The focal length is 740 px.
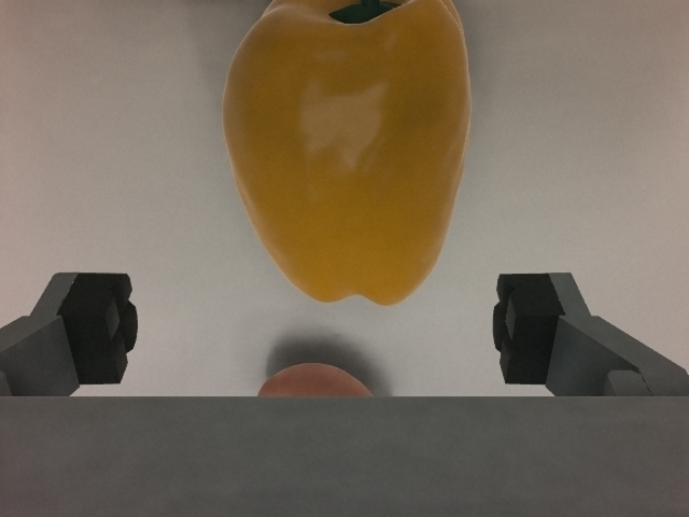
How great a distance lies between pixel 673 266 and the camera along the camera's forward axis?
302 millimetres

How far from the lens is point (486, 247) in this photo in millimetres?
298

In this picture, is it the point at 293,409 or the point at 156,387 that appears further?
the point at 156,387

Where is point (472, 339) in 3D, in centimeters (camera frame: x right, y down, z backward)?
(5.6, 3.6, -32.5)

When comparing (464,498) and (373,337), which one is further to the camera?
(373,337)

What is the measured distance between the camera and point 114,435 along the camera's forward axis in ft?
0.338

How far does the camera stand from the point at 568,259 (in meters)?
0.301

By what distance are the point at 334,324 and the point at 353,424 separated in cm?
21.7

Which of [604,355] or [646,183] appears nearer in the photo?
[604,355]

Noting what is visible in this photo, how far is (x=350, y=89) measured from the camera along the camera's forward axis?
0.614 feet

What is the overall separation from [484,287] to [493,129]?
7.1cm

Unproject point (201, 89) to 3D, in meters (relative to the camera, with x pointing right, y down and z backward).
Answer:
(-0.050, -0.059, -0.262)

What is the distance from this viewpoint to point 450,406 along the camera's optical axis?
0.109m

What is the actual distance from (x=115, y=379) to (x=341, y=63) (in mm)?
94

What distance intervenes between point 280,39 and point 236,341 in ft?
0.554

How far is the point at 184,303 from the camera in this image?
0.315m

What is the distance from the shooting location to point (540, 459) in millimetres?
99
